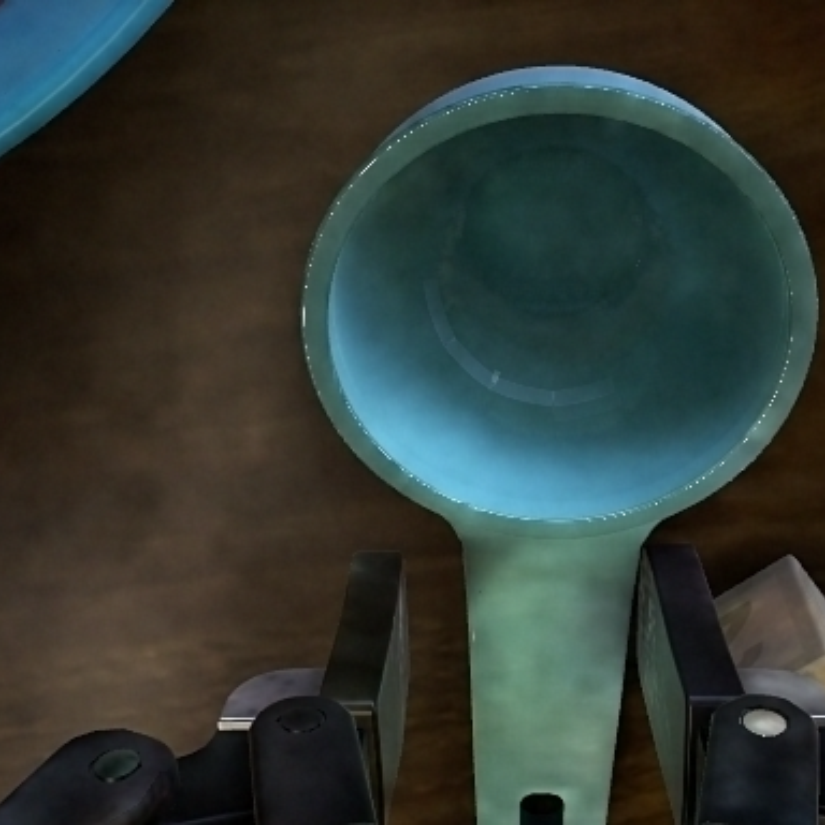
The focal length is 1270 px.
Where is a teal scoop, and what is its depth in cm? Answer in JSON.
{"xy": [480, 362], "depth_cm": 18.7}
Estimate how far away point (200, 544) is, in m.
0.21
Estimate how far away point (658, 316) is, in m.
0.18
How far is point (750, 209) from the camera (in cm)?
16.3
